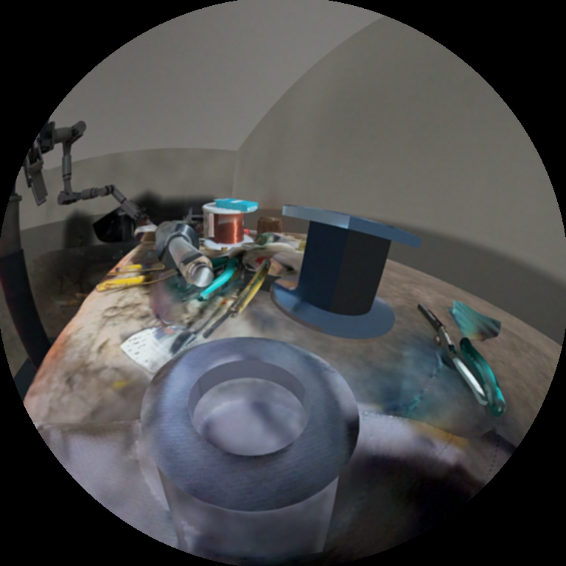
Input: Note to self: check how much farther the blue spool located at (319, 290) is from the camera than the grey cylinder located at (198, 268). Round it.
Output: Around 0.03 metres deeper.
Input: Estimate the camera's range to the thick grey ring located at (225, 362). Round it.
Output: 0.09 metres.
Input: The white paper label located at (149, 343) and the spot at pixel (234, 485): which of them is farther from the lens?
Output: The white paper label located at (149, 343) lies farther out.
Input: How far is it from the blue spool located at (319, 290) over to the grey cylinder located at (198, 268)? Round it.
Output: About 0.10 metres apart.
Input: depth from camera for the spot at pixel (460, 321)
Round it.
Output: Its depth is about 0.17 metres.
